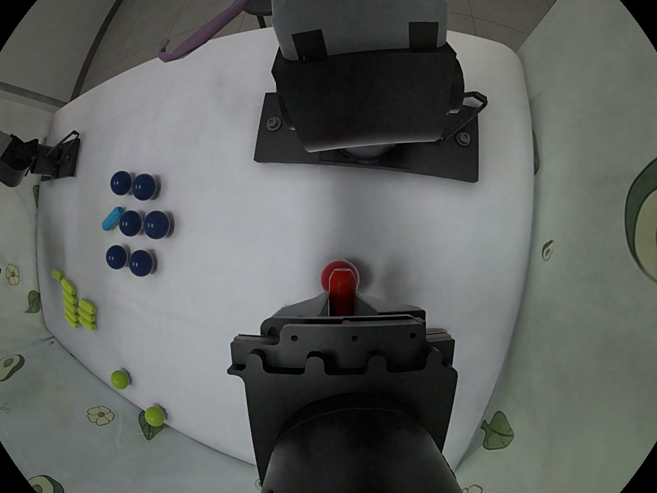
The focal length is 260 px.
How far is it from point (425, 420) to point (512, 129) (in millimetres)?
271

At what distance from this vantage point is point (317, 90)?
8.6 cm

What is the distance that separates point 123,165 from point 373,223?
0.357 meters

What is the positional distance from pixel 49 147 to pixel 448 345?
0.671 meters

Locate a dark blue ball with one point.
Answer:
(151, 225)

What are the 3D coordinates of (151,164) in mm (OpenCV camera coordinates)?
(-231, -108, 278)

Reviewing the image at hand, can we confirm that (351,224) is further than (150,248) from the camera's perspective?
No

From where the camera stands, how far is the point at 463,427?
230mm

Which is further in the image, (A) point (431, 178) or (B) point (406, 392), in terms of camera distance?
(A) point (431, 178)

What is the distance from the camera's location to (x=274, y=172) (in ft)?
0.819

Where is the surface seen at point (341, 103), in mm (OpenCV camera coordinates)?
(5, -56, 93)

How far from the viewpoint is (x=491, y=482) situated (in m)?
0.164

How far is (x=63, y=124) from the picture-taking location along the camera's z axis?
333 mm

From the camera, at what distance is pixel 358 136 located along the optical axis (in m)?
0.111

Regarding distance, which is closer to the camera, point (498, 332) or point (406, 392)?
point (406, 392)

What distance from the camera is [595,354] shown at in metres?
0.094

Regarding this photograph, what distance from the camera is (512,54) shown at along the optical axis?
0.194 metres

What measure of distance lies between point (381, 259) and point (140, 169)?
327mm
